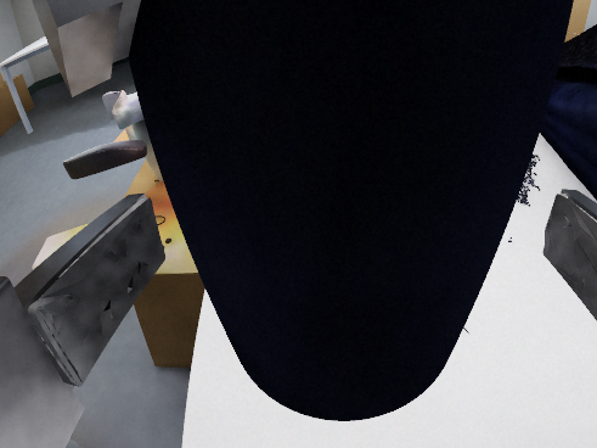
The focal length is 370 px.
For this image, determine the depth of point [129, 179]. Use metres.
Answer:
1.750m from the camera.
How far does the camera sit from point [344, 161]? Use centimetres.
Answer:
It's roughly 2.8cm from the lens.
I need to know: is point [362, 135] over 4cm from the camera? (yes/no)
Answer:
no
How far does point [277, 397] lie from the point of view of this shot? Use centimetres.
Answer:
Roughly 7.2cm.
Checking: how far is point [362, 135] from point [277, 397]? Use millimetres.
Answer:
Best guess: 64mm.
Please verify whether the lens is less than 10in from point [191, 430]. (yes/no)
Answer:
yes
